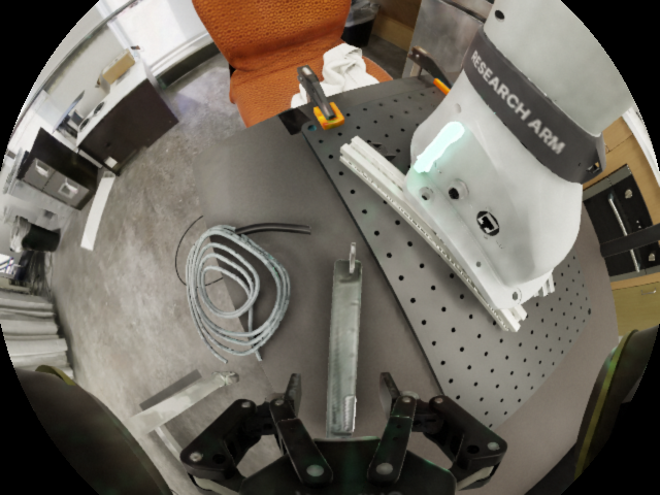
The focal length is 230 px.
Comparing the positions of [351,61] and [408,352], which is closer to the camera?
[408,352]

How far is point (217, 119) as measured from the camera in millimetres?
1198

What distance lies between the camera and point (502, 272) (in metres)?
0.168

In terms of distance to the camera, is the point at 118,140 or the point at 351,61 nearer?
the point at 351,61

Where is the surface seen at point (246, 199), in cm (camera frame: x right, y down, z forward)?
(-9.6, -5.5, 25.4)

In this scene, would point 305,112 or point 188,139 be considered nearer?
point 305,112

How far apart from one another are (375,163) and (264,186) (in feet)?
0.420

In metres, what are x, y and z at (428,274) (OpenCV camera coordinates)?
(0.099, 0.028, 0.220)

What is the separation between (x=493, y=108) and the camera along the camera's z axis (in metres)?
0.099

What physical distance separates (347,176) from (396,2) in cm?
167.4

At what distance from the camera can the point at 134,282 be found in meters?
0.979

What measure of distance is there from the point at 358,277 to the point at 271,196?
136 millimetres

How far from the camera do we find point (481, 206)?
0.505 feet

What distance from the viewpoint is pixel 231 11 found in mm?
362

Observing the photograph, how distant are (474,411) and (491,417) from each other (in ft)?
0.107

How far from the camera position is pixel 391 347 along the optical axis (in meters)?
0.217

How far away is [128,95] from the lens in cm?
77.3
